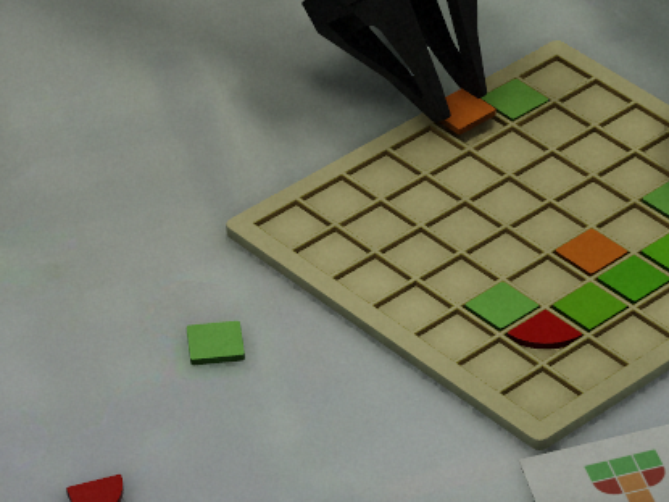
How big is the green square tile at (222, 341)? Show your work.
Physical size ≈ 2.5 cm
Endpoints: (188, 345), (243, 340)
Size in the image = √((243 - 188)² + (345 - 340)²) = 55 px
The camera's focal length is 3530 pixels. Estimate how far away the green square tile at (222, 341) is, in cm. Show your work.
Distance from the camera = focal length × physical size / size in the image = 3530 × 2.5 / 55 = 160.5 cm
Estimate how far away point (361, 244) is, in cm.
168.1
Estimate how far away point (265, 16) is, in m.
1.845
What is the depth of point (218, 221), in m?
1.706
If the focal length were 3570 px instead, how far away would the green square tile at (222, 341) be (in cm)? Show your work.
Distance from the camera = focal length × physical size / size in the image = 3570 × 2.5 / 55 = 162.3 cm
